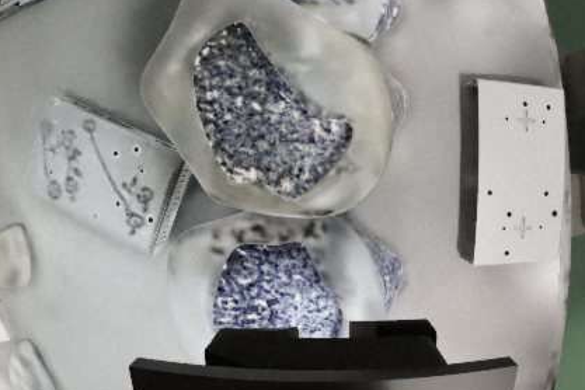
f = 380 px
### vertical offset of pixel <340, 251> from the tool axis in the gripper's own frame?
up by 39 millimeters

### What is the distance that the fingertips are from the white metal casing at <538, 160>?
200 millimeters

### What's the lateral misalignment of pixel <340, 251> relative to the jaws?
right by 9 millimeters

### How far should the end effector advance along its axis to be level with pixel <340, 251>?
34 millimeters

